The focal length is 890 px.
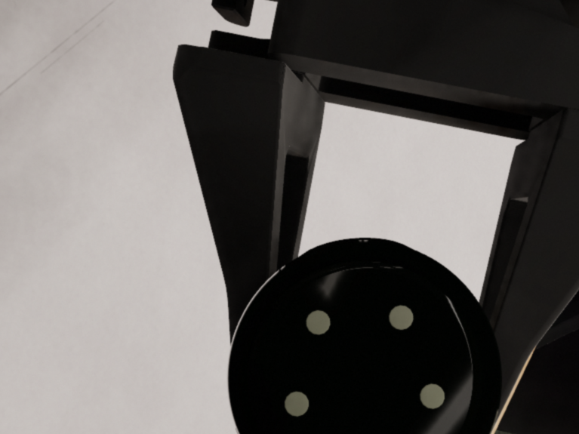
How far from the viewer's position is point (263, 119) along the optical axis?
156mm

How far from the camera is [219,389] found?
39.1 cm

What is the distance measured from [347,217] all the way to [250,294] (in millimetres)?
288

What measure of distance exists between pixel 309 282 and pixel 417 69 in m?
0.045

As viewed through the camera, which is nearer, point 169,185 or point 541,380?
point 169,185

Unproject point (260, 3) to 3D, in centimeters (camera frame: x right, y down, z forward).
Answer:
(-1.3, -9.6, 40.4)

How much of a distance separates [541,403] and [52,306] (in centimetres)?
129.1

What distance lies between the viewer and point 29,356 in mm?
322

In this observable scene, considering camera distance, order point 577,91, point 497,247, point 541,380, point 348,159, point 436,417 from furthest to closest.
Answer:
1. point 541,380
2. point 348,159
3. point 497,247
4. point 577,91
5. point 436,417

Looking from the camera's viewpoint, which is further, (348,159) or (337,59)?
(348,159)

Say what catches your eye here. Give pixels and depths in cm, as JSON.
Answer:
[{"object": "dark cylindrical container", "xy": [363, 321], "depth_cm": 12.6}]

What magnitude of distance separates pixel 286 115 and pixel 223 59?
0.052 feet

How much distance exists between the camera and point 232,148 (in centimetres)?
15.9

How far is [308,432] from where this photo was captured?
0.409ft

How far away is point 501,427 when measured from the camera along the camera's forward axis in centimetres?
148.1

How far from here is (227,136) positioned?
0.519 feet

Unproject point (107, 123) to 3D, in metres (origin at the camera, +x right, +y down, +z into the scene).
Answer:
(-0.069, -0.035, 0.344)

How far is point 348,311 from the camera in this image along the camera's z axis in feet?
0.413
